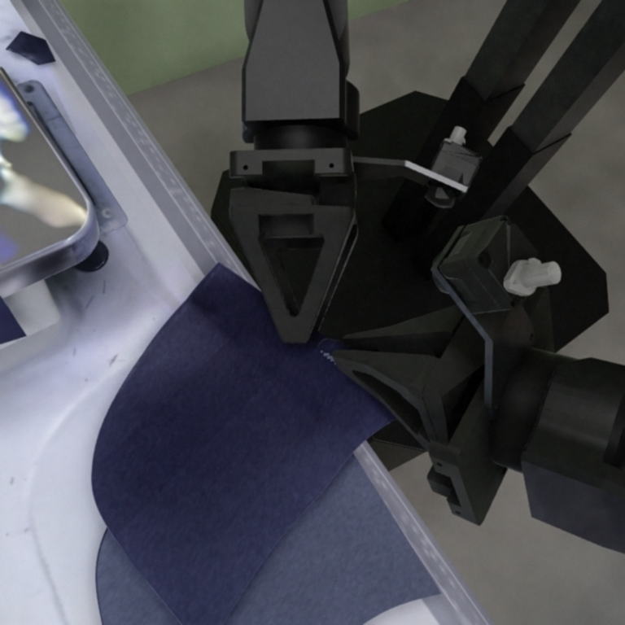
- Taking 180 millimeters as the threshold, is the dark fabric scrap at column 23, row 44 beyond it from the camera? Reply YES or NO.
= YES
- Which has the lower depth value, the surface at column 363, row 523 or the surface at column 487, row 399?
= surface at column 487, row 399
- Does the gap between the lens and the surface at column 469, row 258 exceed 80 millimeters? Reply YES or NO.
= YES
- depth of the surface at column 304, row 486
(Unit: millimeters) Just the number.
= 342
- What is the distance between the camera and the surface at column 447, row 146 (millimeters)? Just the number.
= 329
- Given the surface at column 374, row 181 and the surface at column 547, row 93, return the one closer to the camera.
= surface at column 547, row 93
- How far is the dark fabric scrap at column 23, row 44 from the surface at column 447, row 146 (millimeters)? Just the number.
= 342
